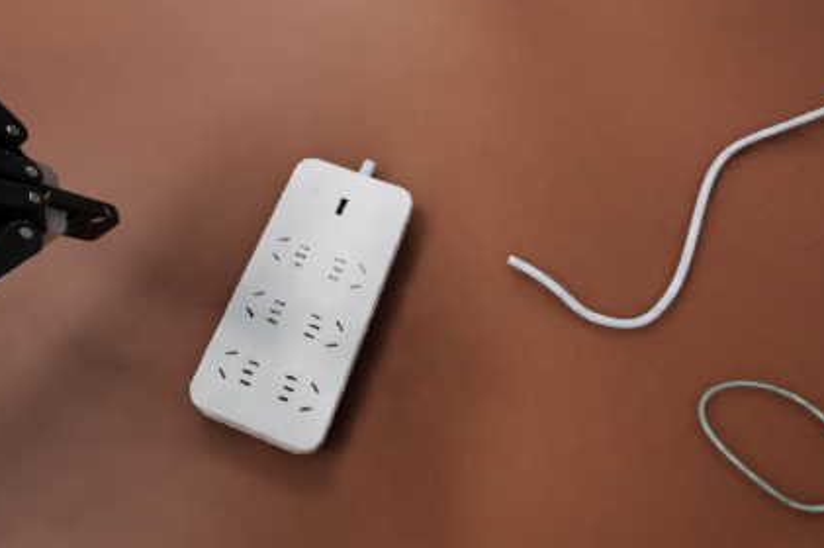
Give me the longest visible dimension of the white power strip at (243, 374). (in centimetres) Just the number.
Answer: 19.9
Where along the depth axis is the power strip cord at (521, 267), counting from the camera in centimetres? Just the number.
Answer: 38.2
Edge to edge, how wide is the white power strip at (243, 374) in centimetres? Just the number.
Answer: 8.9
